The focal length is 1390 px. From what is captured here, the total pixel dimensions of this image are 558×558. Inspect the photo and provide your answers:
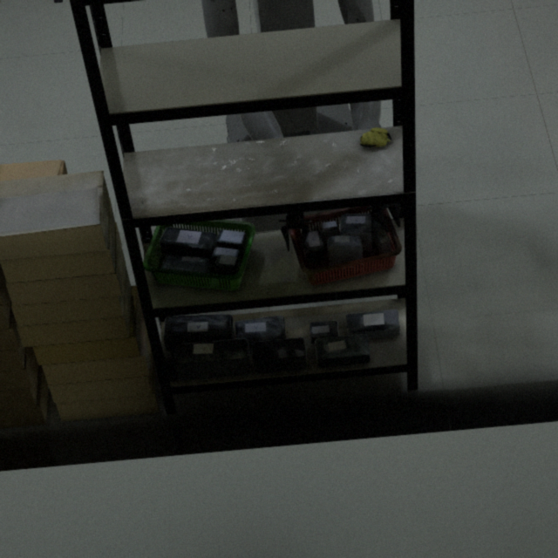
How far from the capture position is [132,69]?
4.03 meters

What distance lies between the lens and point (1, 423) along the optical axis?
4937 millimetres

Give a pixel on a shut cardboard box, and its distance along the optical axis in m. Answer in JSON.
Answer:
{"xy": [75, 318], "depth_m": 4.549}

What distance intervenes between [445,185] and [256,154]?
1.45 metres

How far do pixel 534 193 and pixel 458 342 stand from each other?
2.709 ft

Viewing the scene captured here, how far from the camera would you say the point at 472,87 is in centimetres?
599.3

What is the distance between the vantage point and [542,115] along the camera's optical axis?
583.6 cm

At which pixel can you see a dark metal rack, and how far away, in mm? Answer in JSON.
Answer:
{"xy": [389, 69], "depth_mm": 3933}

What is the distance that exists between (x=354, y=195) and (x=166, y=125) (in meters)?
1.97

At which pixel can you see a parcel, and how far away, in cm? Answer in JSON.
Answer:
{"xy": [388, 322], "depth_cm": 489.2}

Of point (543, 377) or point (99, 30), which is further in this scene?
point (543, 377)

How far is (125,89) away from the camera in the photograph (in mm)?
3969

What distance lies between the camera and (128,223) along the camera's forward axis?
4.23m

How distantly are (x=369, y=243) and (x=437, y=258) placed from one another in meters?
0.83

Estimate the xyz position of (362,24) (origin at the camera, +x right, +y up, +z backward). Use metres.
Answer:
(0.245, 0.748, -4.079)

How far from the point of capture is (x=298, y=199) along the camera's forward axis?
13.804ft

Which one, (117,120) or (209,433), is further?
(209,433)

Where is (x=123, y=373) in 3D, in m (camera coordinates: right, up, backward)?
(-0.536, -0.326, -4.773)

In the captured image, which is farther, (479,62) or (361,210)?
(479,62)

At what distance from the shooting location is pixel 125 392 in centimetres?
485.3
